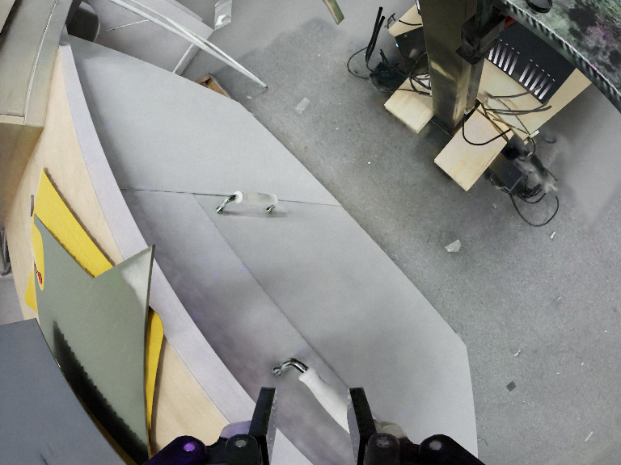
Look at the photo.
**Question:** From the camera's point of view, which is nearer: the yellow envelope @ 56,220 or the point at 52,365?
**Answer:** point at 52,365

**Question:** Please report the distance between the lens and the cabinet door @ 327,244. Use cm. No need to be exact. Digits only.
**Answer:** 58

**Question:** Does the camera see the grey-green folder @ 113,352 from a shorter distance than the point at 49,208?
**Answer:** Yep.

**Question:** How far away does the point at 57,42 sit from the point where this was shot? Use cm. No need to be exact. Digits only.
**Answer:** 31

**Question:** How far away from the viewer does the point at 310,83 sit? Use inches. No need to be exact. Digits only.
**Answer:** 42

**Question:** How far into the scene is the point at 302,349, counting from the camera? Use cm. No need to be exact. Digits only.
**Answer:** 29

